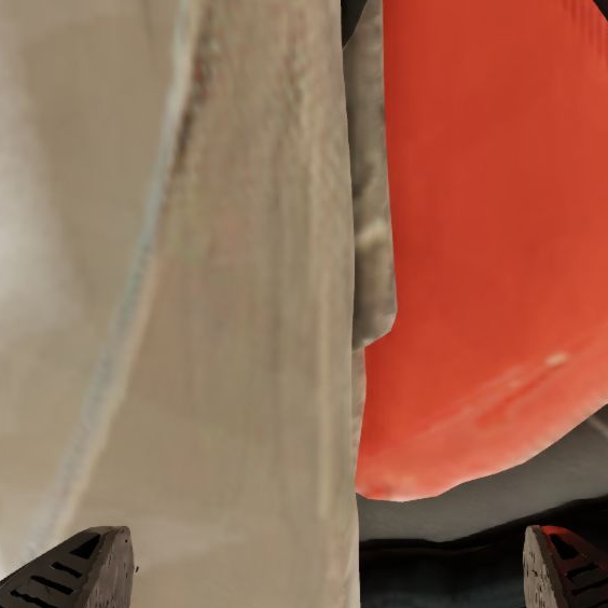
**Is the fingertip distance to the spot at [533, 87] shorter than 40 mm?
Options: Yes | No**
No

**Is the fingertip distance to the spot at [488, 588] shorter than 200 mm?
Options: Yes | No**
Yes

